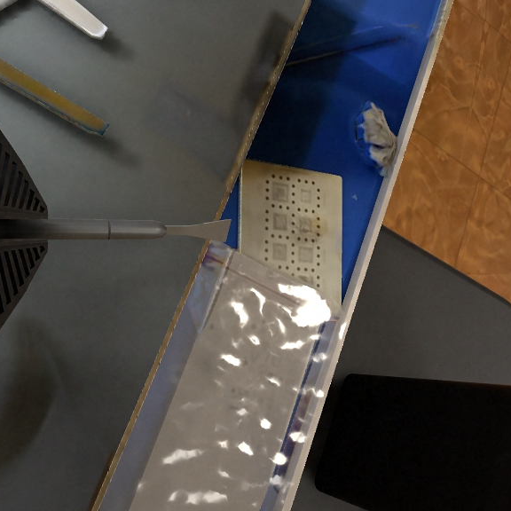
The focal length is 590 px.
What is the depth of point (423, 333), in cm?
82.0
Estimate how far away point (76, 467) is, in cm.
24.0
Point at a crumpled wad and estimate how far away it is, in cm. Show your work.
Position in the image: (383, 145)
Edge pixels: (361, 112), (390, 167)
Size in pixels = √((390 − 361)² + (167 − 112)²) = 62 px
Actual size ≈ 4.5 cm
Depth = focal length × actual size ÷ size in pixels = 590 × 4.5 ÷ 62 = 42.8 cm
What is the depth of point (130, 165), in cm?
26.7
